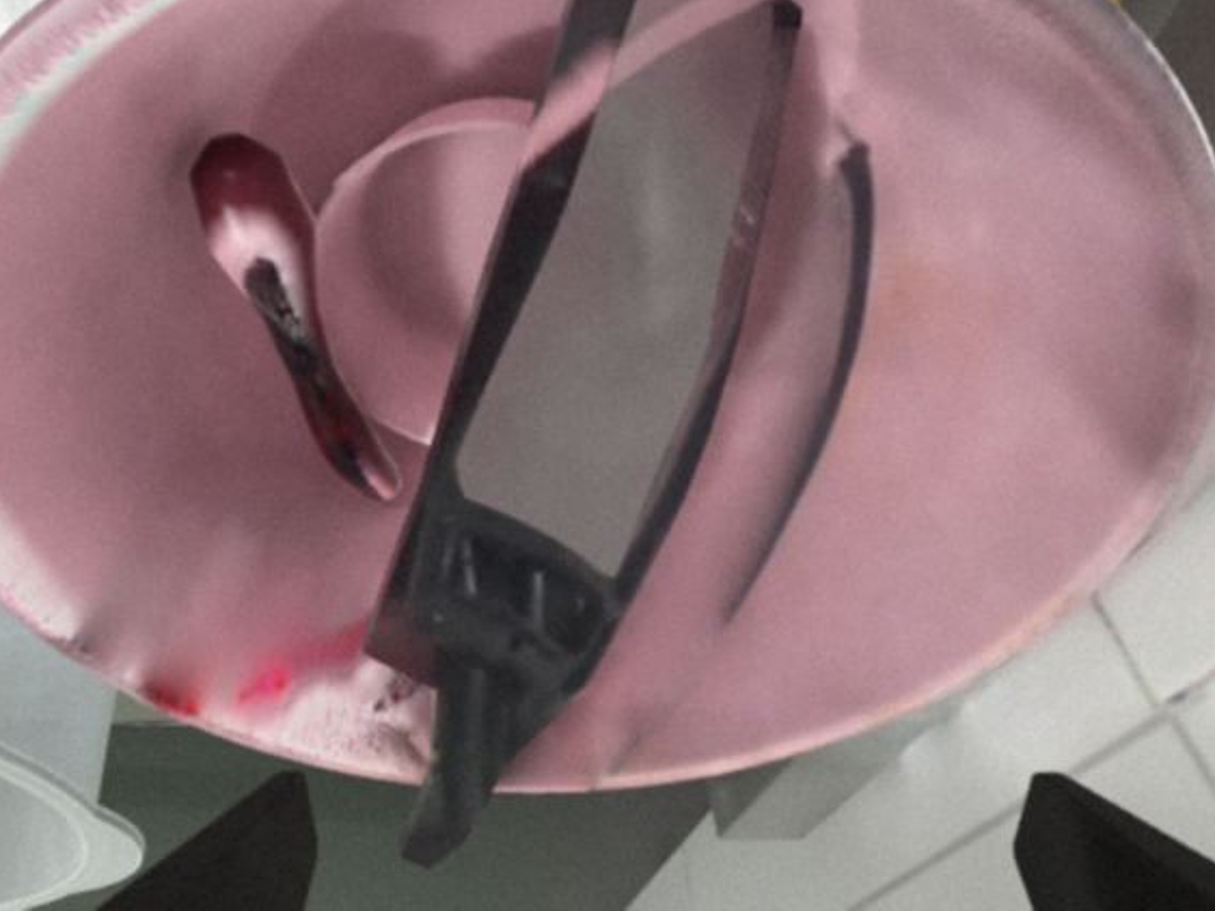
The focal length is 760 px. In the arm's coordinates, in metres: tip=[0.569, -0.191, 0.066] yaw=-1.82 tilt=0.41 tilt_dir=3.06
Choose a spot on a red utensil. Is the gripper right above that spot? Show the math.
Red utensil: pixel (231, 180)
Spot straight below the gripper: (591, 209)
Error right in the picture ≈ -0.085 m
Error up in the picture ≈ 0.015 m
Picture right, in the arm's axes = (cos(yaw), sin(yaw)) = (cos(-1.82), sin(-1.82)) = (-0.247, -0.969)
Picture up, in the arm's axes = (-sin(yaw), cos(yaw)) = (0.969, -0.247)
Move = error right × picture right + error up × picture up = -0.085 × (-0.247, -0.969) + 0.015 × (0.969, -0.247) = (0.036, 0.079) m
New position = tip + move = (0.569, -0.191) + (0.036, 0.079) = (0.605, -0.112) m
Distance to move = √(0.036² + 0.079²) = 0.087 m
Lined up (within 0.02 m)? 0.087 ≥ 0.02, so no
